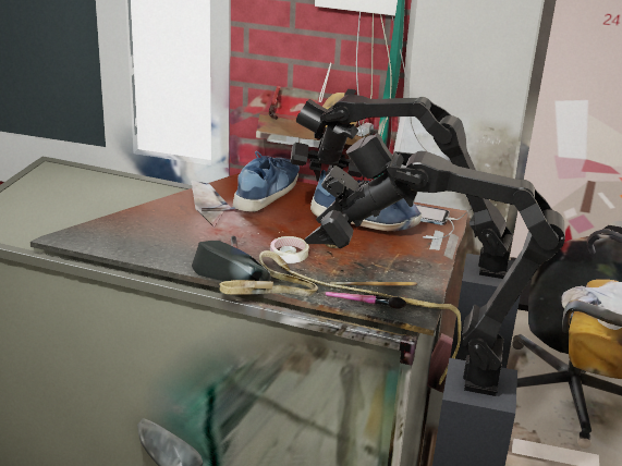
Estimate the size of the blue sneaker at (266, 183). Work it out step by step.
True span ≈ 15.0 cm
Endpoints: (260, 209), (272, 158)
Apparent span = √((272 − 260)² + (209 − 158)²) = 52 px
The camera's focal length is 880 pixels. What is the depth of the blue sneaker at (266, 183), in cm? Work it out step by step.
Distance = focal length × true span ÷ apparent span = 880 × 15.0 ÷ 52 = 253.8 cm
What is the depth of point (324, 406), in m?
2.097
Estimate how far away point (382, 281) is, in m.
2.078
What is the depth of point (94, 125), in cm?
268.3
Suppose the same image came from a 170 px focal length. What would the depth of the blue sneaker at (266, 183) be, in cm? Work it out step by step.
Distance = focal length × true span ÷ apparent span = 170 × 15.0 ÷ 52 = 49.0 cm
